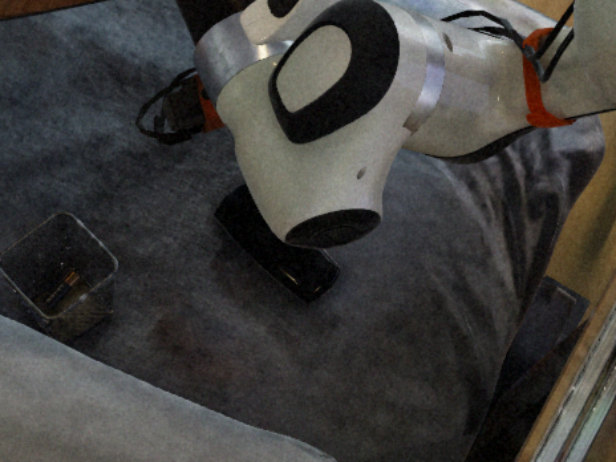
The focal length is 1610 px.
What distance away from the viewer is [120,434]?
1.51m

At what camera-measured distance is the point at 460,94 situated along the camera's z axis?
1112 millimetres

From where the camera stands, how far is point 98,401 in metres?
1.53

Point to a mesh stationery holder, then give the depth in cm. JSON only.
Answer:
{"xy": [72, 315], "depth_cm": 176.1}

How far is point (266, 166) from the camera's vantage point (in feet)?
3.69

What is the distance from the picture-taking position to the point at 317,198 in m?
1.10

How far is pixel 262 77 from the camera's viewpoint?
114.6 cm

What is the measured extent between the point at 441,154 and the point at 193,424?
19.55 inches

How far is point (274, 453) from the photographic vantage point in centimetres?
155.2

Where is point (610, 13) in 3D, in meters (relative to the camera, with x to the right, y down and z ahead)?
(0.175, -0.126, 0.924)

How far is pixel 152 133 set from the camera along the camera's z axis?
1309 millimetres

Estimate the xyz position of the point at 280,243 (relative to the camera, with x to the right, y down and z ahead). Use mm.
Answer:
(-29, 14, 1768)
